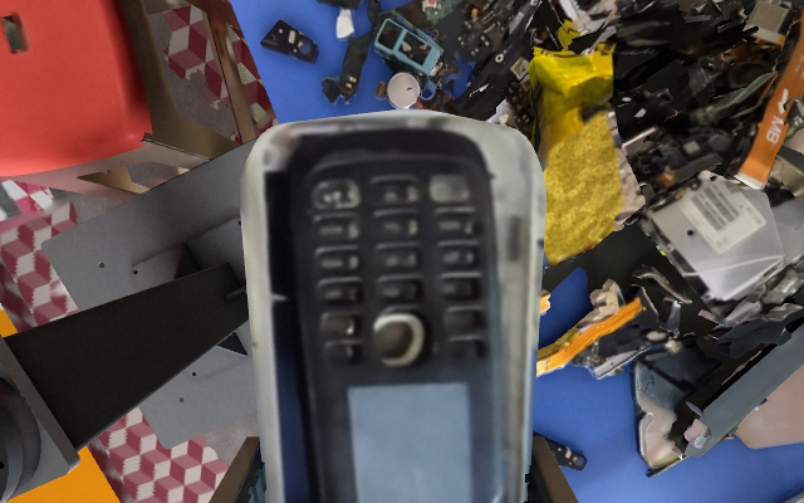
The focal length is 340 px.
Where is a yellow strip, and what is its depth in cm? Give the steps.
Position in the image: (587, 179)
Edge pixels: (580, 54), (595, 246)
Span in pixels = √((595 − 580)² + (246 − 54)²) = 193 px
Real span ≈ 8.5 cm
Distance from the camera = focal length × real span ÷ span in pixels = 340 × 8.5 ÷ 193 = 15.0 cm
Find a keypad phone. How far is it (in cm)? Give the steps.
Position in the image: (395, 239)
Edge pixels: (248, 306), (539, 306)
Span in pixels = 539 − 248 = 291 px
Real span ≈ 6.6 cm
Distance from the camera = focal length × real span ÷ span in pixels = 340 × 6.6 ÷ 291 = 7.7 cm
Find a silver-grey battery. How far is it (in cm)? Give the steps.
Position in the image: (725, 262)
Edge pixels: (682, 183), (761, 280)
Span in pixels = √((761 − 682)² + (280 − 183)²) = 125 px
Real span ≈ 5.2 cm
Distance from the camera = focal length × real span ÷ span in pixels = 340 × 5.2 ÷ 125 = 14.1 cm
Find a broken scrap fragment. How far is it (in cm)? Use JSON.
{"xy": [657, 439], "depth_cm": 20.5}
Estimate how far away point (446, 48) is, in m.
0.17
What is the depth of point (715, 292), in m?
0.15
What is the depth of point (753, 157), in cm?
12.8
